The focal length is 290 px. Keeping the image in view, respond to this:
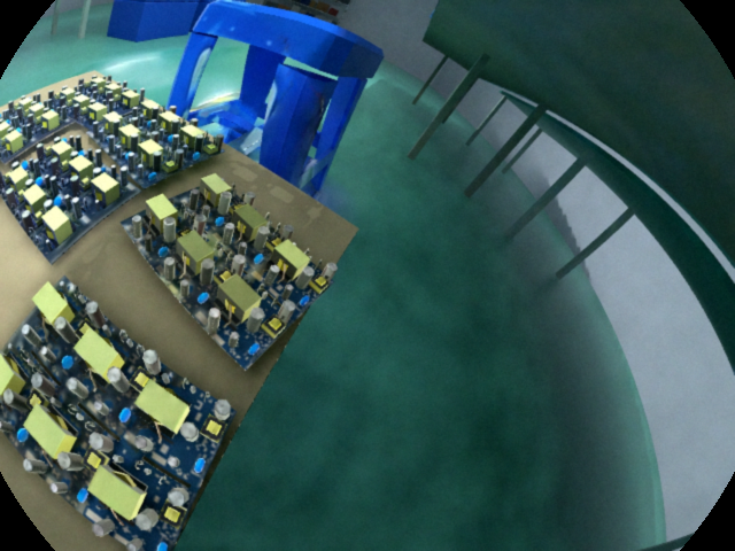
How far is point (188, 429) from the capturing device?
0.094m

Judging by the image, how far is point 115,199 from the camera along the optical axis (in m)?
0.153

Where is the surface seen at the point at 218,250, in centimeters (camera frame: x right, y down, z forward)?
(-10.0, -1.7, 17.5)

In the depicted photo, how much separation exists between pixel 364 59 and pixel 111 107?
1.293 ft

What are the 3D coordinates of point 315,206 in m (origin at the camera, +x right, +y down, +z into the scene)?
(-0.051, -0.068, 0.274)

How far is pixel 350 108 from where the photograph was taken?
58.6cm

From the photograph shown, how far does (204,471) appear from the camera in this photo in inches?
3.82

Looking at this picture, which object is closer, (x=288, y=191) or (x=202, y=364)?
(x=202, y=364)

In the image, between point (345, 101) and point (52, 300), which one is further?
point (345, 101)

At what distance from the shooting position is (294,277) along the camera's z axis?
190mm

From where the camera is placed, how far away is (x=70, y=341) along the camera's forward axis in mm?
88

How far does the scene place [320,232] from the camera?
255 mm

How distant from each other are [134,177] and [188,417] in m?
0.190

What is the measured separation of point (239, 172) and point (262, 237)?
0.365 feet

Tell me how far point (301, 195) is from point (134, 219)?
0.166 metres

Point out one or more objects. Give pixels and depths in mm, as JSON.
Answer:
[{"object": "circuit panel", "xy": [152, 503], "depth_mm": 73}, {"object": "blue plastic stool", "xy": [341, 51], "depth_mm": 312}]

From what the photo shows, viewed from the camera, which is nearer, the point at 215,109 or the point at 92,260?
the point at 92,260

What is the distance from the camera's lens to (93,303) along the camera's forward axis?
0.096 meters
